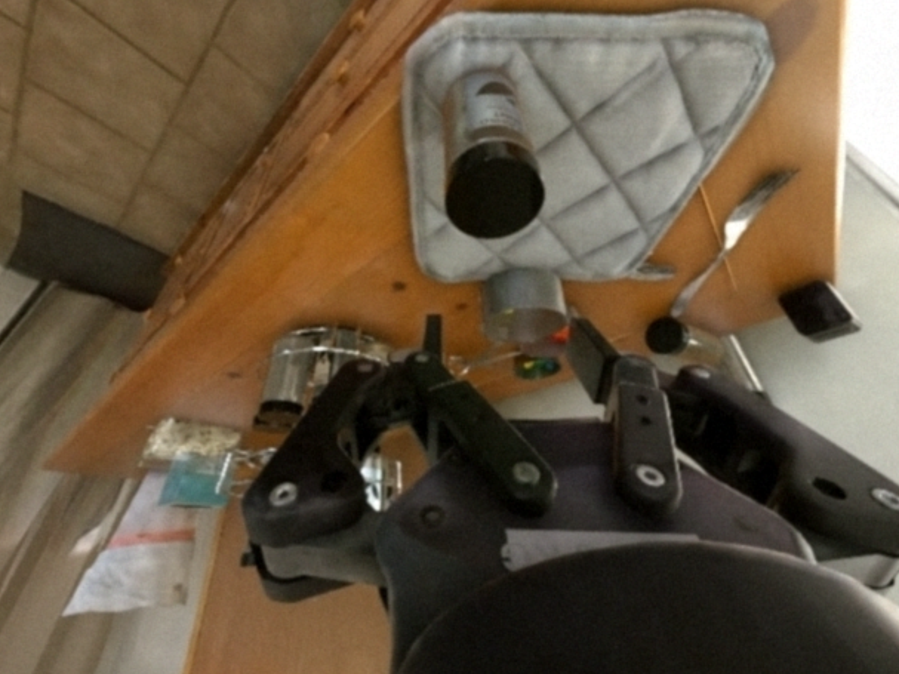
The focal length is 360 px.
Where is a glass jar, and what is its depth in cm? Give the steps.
Position in the image: (479, 116)
Edge pixels: (444, 126), (521, 107)
Span in pixels = √((521 - 444)² + (126 - 107)²) = 79 px
Real span ≈ 3.8 cm
Distance from the camera = focal length × real span / span in pixels = 360 × 3.8 / 79 = 17.3 cm
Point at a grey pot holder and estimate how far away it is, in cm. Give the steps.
Position in the image: (650, 129)
Edge pixels: (404, 147), (731, 144)
Span in pixels = √((731 - 404)² + (147 - 144)²) = 327 px
Real span ≈ 21.4 cm
Distance from the camera = focal length × real span / span in pixels = 360 × 21.4 / 327 = 23.6 cm
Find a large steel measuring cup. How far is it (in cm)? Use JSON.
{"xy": [544, 311], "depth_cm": 38.2}
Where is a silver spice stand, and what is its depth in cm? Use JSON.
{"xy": [310, 334], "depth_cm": 43.0}
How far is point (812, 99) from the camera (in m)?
0.22
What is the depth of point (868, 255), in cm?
42.6
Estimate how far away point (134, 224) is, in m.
1.42
